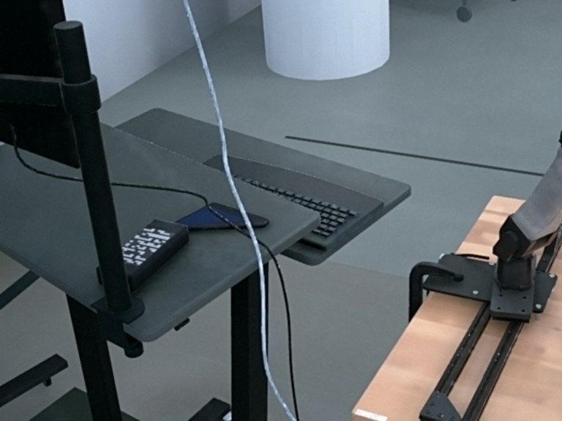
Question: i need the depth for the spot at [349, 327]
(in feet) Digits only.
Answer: 10.1

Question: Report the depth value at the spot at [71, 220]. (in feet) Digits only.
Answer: 5.8

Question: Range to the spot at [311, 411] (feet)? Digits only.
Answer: 9.0

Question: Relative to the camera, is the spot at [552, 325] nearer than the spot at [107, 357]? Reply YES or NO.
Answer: YES

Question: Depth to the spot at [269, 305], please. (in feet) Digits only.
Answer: 10.6

